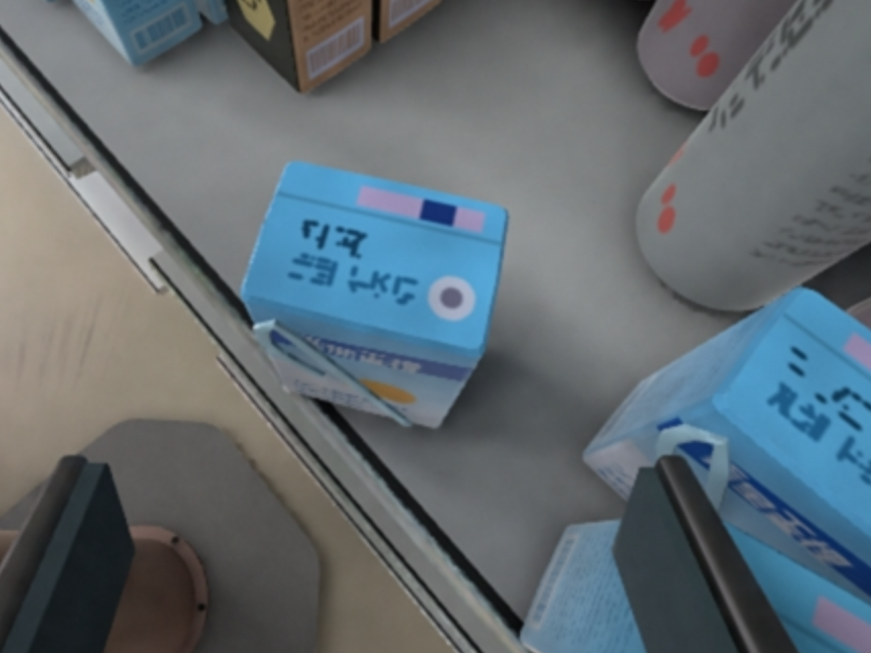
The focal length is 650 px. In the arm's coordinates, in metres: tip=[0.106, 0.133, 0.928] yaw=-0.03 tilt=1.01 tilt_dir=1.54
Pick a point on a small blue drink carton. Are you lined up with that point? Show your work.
Small blue drink carton: at (423, 286)
Going straight down, the gripper lands at: (365, 544)
Error right in the image: about 0.011 m
Error up in the image: about 0.042 m
Image right, in the arm's axes = (cos(yaw), sin(yaw)) = (cos(-0.03), sin(-0.03)) = (1.000, -0.030)
Image up, in the arm's axes = (-sin(yaw), cos(yaw)) = (0.030, 1.000)
Move = error right * image right + error up * image up = 0.011 * (1.000, -0.030) + 0.042 * (0.030, 1.000) = (0.012, 0.042) m
New position = tip + move = (0.106, 0.133) + (0.012, 0.042) = (0.118, 0.175) m
Length of the move = sqrt(0.012^2 + 0.042^2) = 0.044 m
Lined up (within 0.02 m)? 0.044 >= 0.02, so no
